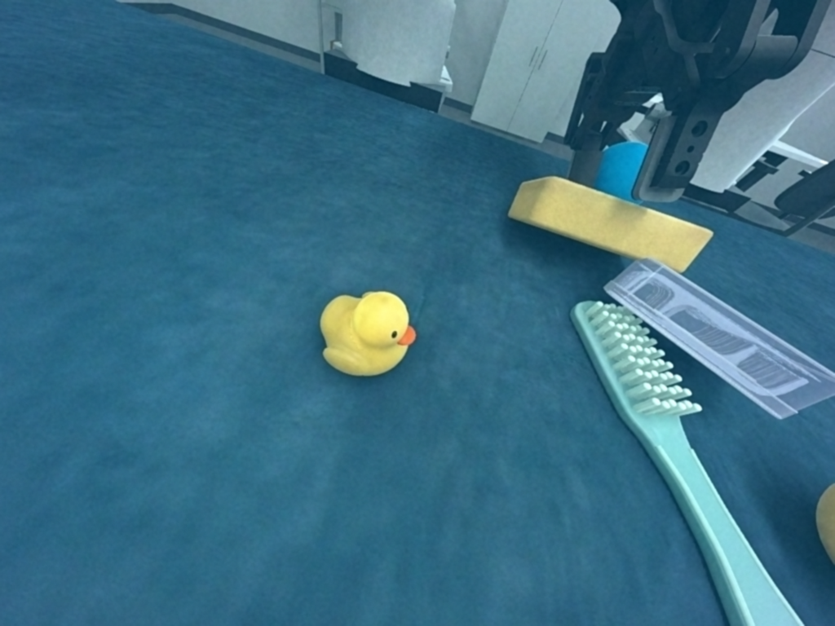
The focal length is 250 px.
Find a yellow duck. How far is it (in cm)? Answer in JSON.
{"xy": [362, 323], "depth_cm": 8.6}
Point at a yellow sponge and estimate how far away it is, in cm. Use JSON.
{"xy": [548, 199], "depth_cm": 15.3}
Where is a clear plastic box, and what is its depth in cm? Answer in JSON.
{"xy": [714, 332], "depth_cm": 11.8}
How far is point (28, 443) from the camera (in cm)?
7.3
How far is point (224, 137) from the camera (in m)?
0.196
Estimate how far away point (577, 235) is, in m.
0.159
